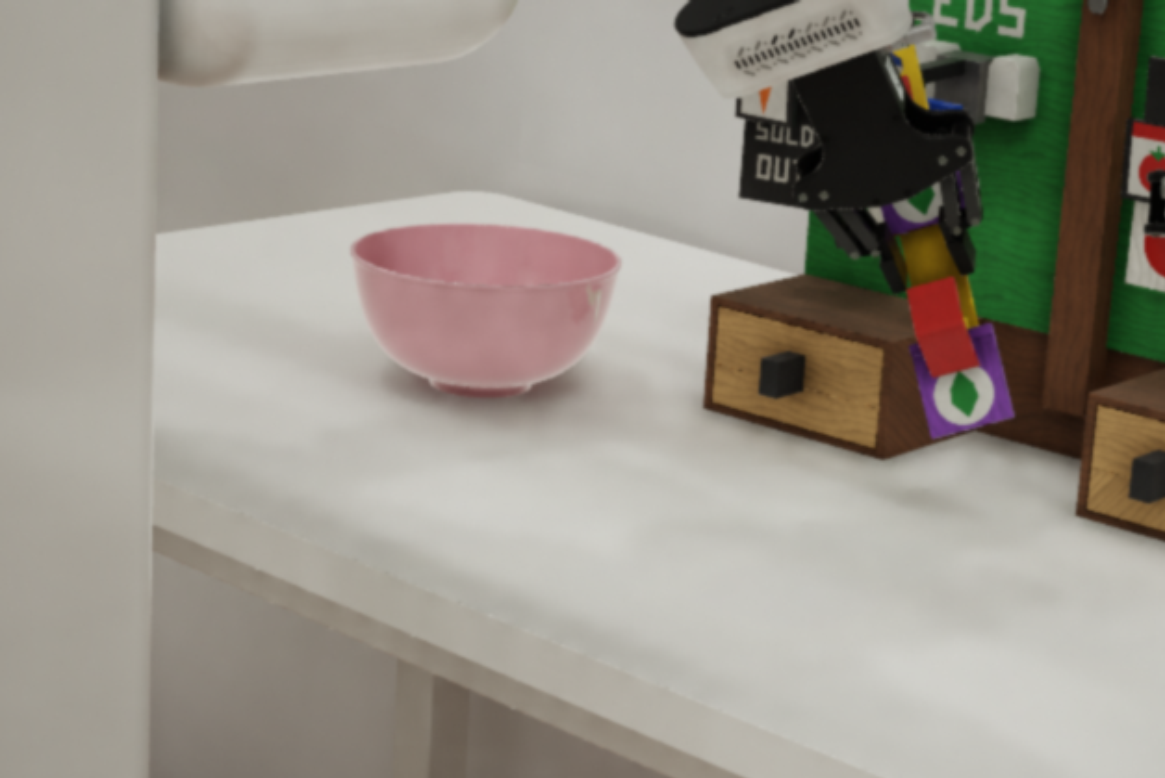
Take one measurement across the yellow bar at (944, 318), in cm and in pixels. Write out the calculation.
Physical size ≈ 7.5 cm
Edge pixels: (923, 228), (957, 373)
Size in the image = √((957 - 923)² + (373 - 228)²) = 149 px
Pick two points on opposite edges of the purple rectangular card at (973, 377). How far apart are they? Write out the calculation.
Physical size ≈ 4.2 cm
Edge pixels: (920, 391), (1003, 370)
Size in the image = √((1003 - 920)² + (391 - 370)²) = 86 px
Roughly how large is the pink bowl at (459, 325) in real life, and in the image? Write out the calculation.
Physical size ≈ 13.3 cm
Edge pixels: (361, 310), (608, 310)
Size in the image = 608 - 361 = 247 px
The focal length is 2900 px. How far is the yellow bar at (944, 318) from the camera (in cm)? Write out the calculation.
Depth = focal length × physical size / size in the image = 2900 × 7.5 / 149 = 146.0 cm
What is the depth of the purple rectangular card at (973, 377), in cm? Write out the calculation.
Depth = focal length × physical size / size in the image = 2900 × 4.2 / 86 = 141.6 cm
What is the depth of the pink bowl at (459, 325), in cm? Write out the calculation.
Depth = focal length × physical size / size in the image = 2900 × 13.3 / 247 = 156.2 cm
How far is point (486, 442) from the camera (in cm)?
150.7
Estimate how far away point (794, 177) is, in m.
1.547
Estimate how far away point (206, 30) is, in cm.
99.3
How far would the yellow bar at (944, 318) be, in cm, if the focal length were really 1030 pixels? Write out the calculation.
Depth = focal length × physical size / size in the image = 1030 × 7.5 / 149 = 51.8 cm
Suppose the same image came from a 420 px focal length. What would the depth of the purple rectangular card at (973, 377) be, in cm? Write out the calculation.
Depth = focal length × physical size / size in the image = 420 × 4.2 / 86 = 20.5 cm
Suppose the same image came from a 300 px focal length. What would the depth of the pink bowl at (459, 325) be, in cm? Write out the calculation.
Depth = focal length × physical size / size in the image = 300 × 13.3 / 247 = 16.2 cm
